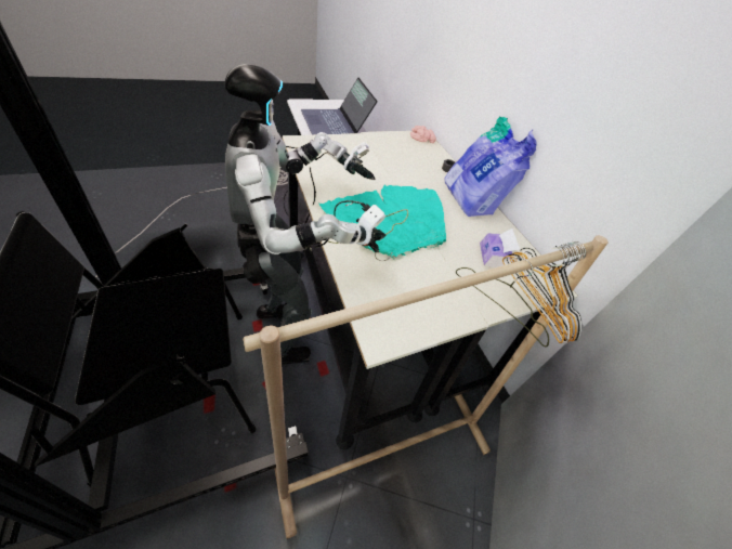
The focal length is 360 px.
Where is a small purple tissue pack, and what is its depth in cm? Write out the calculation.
Location: (494, 251)
Opposite edges: (480, 252), (518, 245)
Apparent size = √((518 - 480)² + (252 - 245)²) = 39 px
Real size ≈ 13.3 cm
Depth = focal length · real size / apparent size = 360 · 13.3 / 39 = 122.8 cm
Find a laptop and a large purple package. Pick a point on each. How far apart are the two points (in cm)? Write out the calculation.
Laptop: pixel (337, 121), depth ≈ 223.4 cm
Large purple package: pixel (495, 170), depth ≈ 136.8 cm
Offset across the image ≈ 87.1 cm
Depth offset = 223.4 - 136.8 = 86.6 cm
Straight-line distance = √(offset across the image² + depth offset²) = √(87.1² + 86.6²) = 122.8 cm
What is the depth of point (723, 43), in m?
0.794
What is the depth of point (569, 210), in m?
1.224
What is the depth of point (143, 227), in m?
2.121
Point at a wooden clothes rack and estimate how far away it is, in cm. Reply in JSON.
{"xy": [275, 399], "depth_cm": 69.8}
